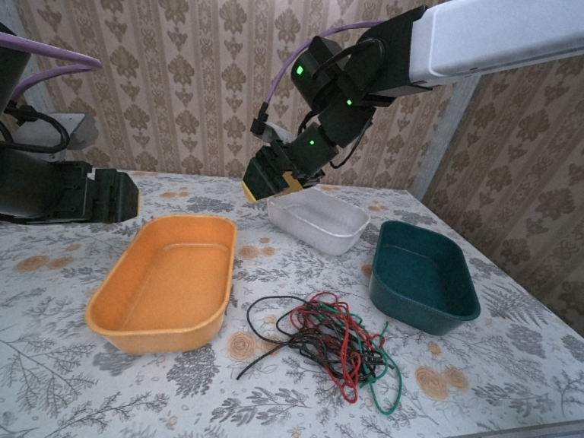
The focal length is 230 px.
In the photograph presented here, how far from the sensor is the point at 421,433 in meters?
0.261

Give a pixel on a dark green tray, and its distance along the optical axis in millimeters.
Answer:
(418, 294), 438 millimeters

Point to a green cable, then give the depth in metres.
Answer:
[379, 376], 0.279 metres

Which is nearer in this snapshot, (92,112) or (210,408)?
(210,408)

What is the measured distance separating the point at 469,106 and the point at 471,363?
731 mm

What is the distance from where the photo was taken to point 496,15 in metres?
0.166

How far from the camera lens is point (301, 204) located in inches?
26.55

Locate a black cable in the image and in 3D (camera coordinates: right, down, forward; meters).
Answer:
(287,296), at (-0.006, 0.120, 0.353)

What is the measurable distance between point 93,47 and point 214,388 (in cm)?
81.7

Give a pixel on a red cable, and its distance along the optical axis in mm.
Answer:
(350, 379), 256 mm

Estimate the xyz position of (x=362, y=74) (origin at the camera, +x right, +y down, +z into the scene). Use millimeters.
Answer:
(69, -143, 225)

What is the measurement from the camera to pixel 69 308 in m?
0.332

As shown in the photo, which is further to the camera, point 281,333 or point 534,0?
point 281,333

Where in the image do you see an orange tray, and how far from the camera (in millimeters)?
[174,280], 394 millimeters

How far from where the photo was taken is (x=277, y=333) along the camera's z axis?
340 millimetres

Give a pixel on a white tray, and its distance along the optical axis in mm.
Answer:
(324, 220), 627 mm

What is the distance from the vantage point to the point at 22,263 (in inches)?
15.24

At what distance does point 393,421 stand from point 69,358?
0.397m

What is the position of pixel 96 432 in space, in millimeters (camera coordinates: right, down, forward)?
(-196, 214, 229)

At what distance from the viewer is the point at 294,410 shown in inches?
10.42

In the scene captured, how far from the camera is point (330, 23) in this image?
61.1cm

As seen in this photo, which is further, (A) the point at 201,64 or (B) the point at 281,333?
(A) the point at 201,64
